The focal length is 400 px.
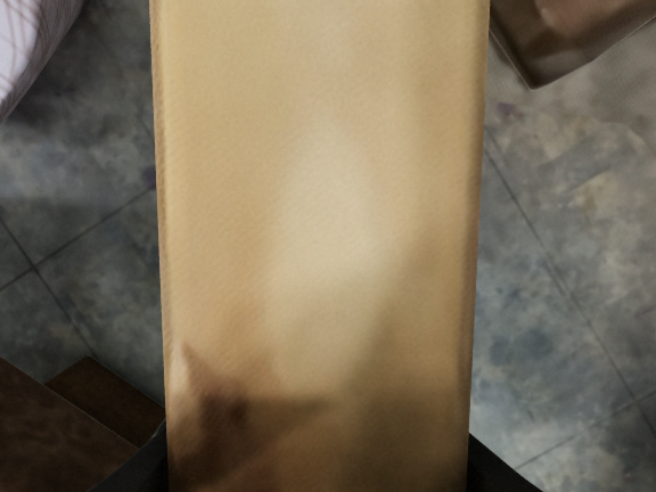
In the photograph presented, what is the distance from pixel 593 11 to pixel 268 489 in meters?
0.263

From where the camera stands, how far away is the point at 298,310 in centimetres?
6.5

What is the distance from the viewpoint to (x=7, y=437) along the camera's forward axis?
174 mm

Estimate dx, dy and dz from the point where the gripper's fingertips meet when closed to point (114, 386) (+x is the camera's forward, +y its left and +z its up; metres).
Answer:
(0.168, 0.145, -0.053)

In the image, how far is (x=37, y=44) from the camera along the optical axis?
16.8 cm

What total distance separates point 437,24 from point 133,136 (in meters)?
0.261

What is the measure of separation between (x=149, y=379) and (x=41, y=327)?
0.088 metres

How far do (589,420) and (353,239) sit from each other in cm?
32.4

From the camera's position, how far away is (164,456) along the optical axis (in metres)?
0.072

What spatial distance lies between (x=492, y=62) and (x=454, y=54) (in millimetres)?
248

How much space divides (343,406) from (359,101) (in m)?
0.049

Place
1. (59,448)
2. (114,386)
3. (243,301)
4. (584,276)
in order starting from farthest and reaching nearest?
(584,276), (114,386), (59,448), (243,301)

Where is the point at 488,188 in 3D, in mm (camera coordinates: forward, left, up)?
(283, -108, 39)

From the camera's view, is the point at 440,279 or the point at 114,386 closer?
the point at 440,279

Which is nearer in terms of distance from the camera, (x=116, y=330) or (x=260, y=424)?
(x=260, y=424)

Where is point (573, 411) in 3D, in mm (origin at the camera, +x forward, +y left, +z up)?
(300, -174, -118)

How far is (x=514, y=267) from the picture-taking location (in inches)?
11.36

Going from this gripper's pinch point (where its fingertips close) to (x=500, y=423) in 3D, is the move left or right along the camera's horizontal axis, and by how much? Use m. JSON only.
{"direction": "right", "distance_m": 0.127}

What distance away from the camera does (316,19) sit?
0.060 meters

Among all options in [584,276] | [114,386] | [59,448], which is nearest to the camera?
[59,448]

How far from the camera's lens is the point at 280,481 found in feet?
0.225

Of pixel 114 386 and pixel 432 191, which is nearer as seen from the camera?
pixel 432 191

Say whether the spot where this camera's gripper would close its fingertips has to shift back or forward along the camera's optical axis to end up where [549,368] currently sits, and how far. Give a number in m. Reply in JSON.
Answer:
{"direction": "forward", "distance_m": 0.195}

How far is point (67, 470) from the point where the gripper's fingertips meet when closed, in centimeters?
15.4

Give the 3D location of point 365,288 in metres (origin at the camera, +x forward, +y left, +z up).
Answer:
(0.066, -0.006, -0.007)

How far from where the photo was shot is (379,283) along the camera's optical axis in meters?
0.066

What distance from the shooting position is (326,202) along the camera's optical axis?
0.063m
